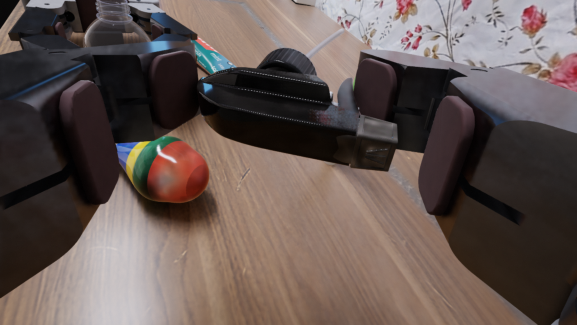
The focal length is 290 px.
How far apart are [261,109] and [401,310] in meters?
0.224

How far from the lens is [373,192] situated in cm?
34.6

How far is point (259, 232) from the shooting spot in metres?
0.271

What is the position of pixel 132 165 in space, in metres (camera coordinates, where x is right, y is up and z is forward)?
(-0.131, -0.003, 0.241)

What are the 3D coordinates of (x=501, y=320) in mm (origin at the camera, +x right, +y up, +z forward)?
(191, -141, 257)

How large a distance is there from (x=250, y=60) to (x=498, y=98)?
1.733 ft

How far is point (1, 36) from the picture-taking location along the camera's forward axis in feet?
1.384

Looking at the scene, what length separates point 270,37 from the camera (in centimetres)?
65.9

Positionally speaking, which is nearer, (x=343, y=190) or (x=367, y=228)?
(x=367, y=228)

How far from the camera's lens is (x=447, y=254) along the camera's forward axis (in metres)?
0.300

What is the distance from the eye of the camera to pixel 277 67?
13.6 centimetres

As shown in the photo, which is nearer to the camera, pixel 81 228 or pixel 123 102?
pixel 81 228

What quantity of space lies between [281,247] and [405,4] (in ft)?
2.175

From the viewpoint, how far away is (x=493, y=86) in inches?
2.84

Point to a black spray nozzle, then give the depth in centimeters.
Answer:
[296, 101], 11.8 centimeters

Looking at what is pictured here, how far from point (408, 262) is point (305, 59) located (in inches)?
9.09

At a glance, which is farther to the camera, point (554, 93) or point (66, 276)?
point (66, 276)

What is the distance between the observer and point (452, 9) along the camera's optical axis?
572 mm
